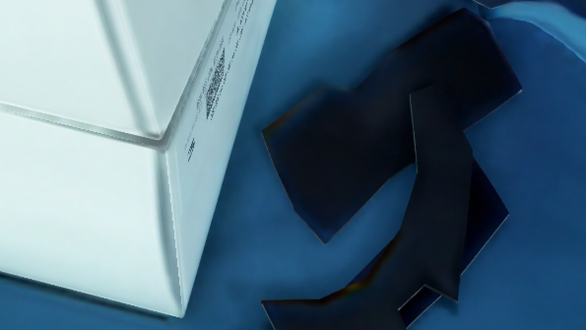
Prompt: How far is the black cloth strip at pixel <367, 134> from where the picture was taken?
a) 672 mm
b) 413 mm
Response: b) 413 mm

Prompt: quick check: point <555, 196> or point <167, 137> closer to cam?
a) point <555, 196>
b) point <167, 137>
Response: b) point <167, 137>

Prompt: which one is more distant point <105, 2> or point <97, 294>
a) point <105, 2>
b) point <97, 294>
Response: b) point <97, 294>

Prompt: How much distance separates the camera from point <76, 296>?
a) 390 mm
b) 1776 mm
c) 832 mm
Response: a) 390 mm

